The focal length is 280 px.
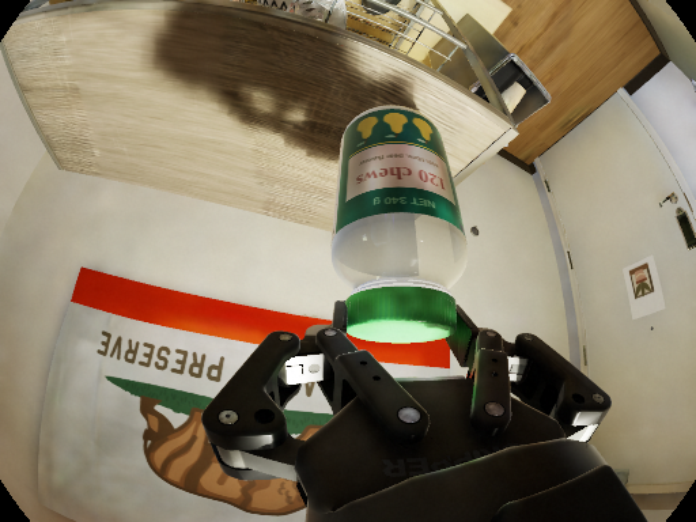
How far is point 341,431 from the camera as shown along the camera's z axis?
0.221ft

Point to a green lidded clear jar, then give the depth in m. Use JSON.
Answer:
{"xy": [422, 226], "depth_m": 0.134}

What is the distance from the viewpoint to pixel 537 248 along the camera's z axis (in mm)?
1512

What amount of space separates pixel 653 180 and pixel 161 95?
203.0 centimetres

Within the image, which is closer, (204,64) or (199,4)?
(199,4)

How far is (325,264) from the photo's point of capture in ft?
3.23

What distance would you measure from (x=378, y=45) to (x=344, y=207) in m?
0.15

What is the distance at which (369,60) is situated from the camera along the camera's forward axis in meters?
0.19

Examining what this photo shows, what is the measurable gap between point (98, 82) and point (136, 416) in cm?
84.8

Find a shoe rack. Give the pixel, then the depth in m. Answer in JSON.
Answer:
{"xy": [208, 121], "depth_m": 0.255}

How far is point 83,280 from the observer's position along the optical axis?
649 mm

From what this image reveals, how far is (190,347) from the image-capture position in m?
0.72

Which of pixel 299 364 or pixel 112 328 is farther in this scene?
pixel 112 328

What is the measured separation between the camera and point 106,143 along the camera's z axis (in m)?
0.27

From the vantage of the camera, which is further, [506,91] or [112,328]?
[112,328]

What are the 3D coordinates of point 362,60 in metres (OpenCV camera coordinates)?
(0.012, -0.163, 0.191)

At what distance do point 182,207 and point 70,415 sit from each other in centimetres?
83.3

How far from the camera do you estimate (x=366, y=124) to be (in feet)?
0.59

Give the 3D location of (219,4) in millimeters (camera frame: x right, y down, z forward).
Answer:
(-99, -197, 138)
